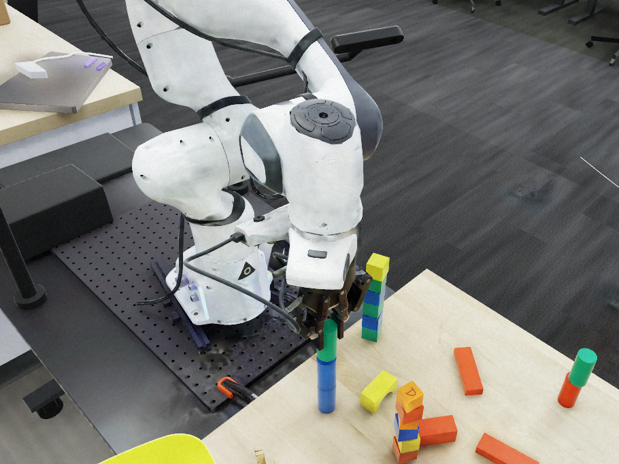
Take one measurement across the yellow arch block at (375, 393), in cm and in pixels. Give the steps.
True size ≈ 6.6 cm
Opposite edges: (363, 407), (392, 376)
Size in pixels = √((392 − 363)² + (407 − 376)²) = 42 px
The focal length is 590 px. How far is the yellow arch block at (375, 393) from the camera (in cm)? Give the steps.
Distance = focal length × true size ÷ size in pixels = 590 × 6.6 ÷ 42 = 92.7 cm
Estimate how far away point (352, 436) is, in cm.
90.4
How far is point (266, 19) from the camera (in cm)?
74.4
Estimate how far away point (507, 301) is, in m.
2.40
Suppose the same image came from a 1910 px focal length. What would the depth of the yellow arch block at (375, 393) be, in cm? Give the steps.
Distance = focal length × true size ÷ size in pixels = 1910 × 6.6 ÷ 42 = 300.1 cm
